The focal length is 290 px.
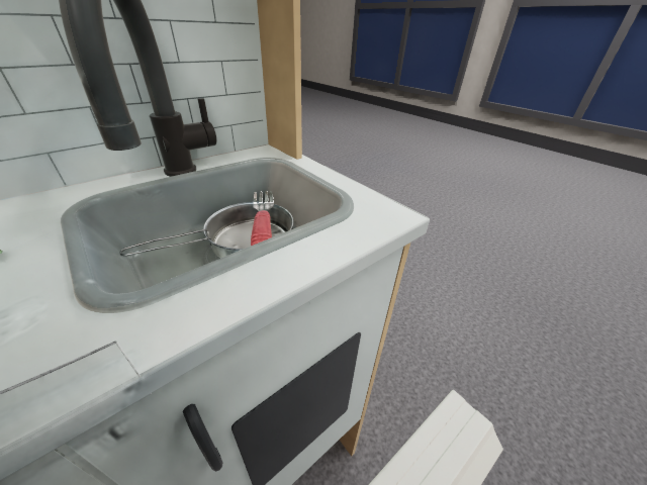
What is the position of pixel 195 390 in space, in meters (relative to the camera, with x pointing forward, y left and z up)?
(0.199, 0.088, -0.102)

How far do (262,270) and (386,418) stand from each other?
697 millimetres

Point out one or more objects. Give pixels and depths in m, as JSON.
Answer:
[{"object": "silver metal pot", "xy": [233, 229], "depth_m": 0.368}, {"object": "tap spout", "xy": [101, 72], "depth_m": 0.184}, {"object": "tap lever", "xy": [211, 132], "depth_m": 0.345}, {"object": "fork", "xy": [263, 228], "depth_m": 0.303}]

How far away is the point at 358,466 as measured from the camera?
651 millimetres

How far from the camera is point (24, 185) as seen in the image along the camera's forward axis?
0.963 feet

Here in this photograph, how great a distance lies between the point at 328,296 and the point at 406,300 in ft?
2.861

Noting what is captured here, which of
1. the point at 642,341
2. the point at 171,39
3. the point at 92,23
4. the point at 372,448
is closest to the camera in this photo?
the point at 92,23

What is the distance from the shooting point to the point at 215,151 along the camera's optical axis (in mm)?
400

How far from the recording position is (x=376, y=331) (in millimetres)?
371

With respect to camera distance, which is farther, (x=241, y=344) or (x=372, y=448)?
(x=372, y=448)

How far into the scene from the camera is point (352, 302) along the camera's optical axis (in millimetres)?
287

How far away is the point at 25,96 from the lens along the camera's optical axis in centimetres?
26.5

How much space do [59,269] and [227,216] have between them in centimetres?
17.9

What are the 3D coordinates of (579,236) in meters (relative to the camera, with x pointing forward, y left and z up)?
(1.427, -1.261, 0.027)

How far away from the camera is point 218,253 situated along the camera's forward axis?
1.032 feet

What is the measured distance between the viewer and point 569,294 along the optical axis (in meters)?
1.106

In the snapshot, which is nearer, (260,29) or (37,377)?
(37,377)
